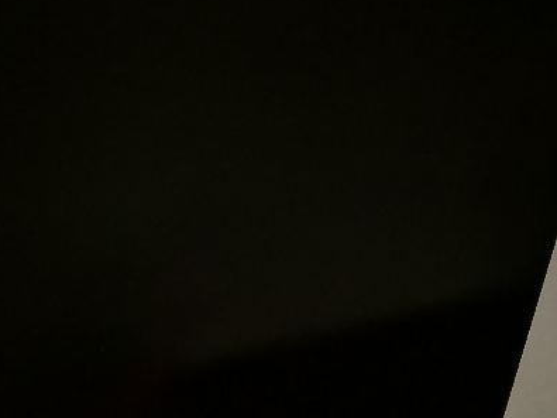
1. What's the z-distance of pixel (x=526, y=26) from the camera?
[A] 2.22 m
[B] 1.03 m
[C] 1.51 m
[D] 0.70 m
[A]
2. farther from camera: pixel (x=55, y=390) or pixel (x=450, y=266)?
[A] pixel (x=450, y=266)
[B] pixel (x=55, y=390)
[A]
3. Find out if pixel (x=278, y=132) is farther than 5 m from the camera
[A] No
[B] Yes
[A]
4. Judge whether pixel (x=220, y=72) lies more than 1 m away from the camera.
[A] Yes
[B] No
[A]
